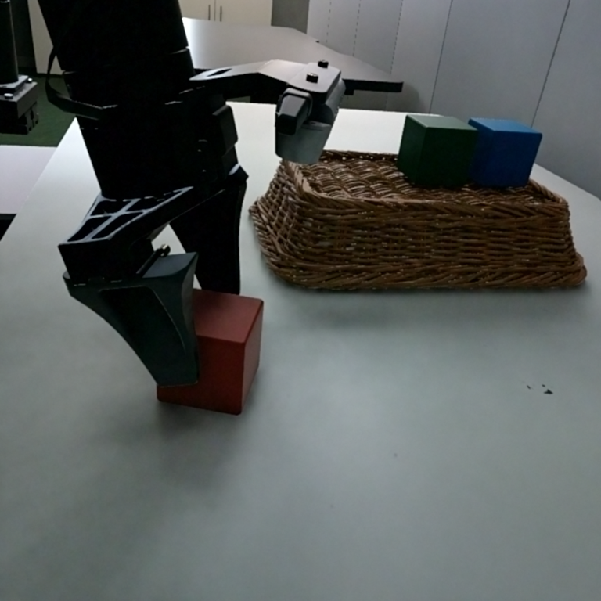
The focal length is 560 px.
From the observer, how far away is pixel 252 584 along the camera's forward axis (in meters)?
0.226

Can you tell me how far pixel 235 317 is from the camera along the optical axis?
307mm

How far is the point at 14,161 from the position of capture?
1.446 metres

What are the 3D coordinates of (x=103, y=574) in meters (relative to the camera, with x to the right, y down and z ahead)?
(-0.079, 0.110, 0.224)

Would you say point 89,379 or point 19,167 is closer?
point 89,379

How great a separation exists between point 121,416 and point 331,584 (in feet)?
0.466

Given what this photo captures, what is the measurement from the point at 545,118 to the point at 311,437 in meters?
0.803

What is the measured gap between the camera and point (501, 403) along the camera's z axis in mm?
344

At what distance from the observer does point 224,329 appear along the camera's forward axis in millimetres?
295

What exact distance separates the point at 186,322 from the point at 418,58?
1.355 metres

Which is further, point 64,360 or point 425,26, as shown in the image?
point 425,26

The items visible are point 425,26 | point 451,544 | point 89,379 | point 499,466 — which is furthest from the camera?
point 425,26

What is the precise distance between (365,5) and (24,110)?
1520mm

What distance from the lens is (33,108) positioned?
0.681 m

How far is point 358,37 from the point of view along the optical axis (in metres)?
1.923

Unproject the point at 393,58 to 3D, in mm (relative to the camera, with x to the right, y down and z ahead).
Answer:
(271, -708, 1623)

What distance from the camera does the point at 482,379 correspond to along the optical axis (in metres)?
0.364
